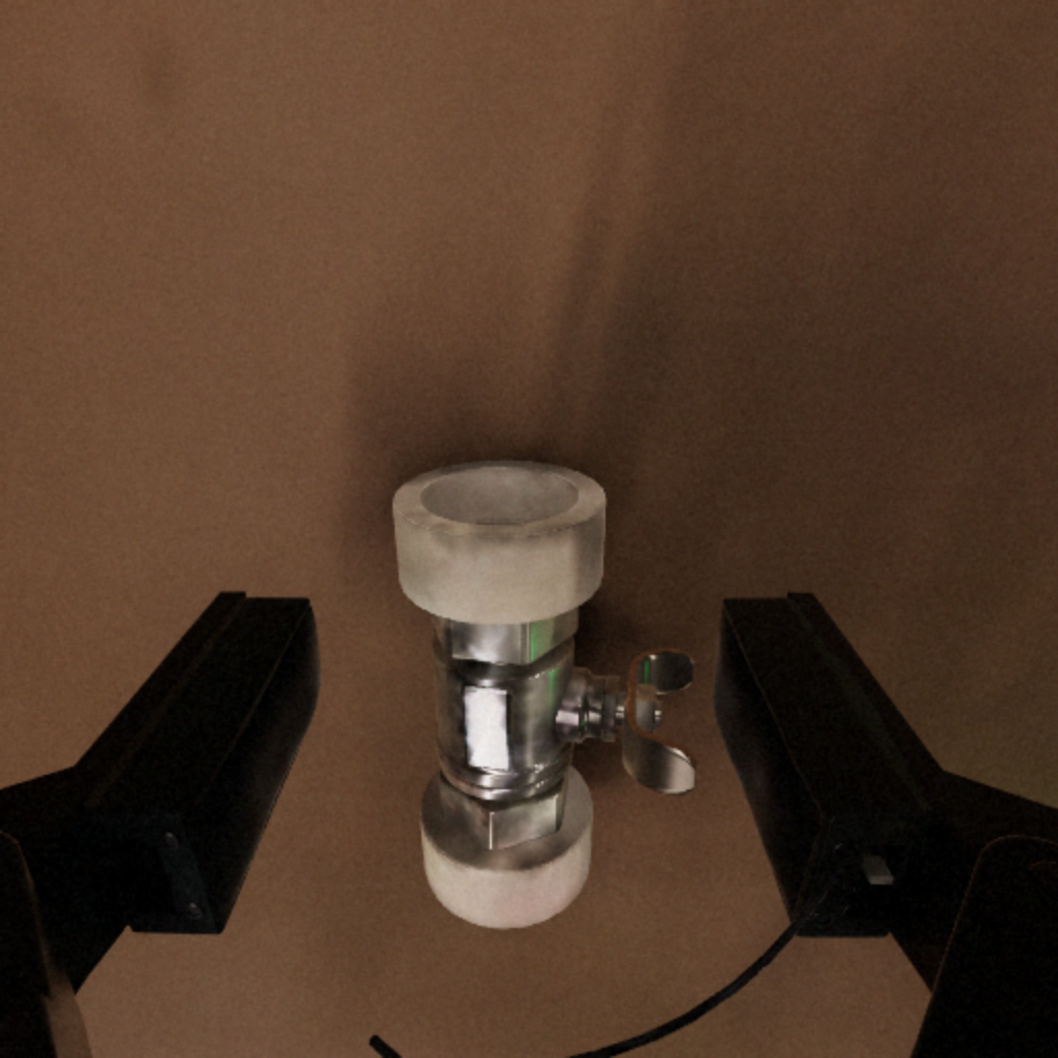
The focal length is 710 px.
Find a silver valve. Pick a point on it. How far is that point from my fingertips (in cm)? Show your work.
Where the fingertips would meet: at (515, 612), depth ≈ 13.2 cm
Silver valve: at (511, 740), depth ≈ 15.2 cm
Ahead = object depth - fingertip depth = 15.2 - 13.2 = 2.0 cm
Right of the fingertips ≈ -0.1 cm
Down from the fingertips ≈ 3.0 cm
Straight-line distance = √(ahead² + right² + down²) = √(2.0² + (-0.1)² + 3.0²) = 3.6 cm
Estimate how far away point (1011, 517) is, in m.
0.174
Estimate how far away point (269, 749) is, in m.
0.095
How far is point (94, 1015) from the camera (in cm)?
24.8
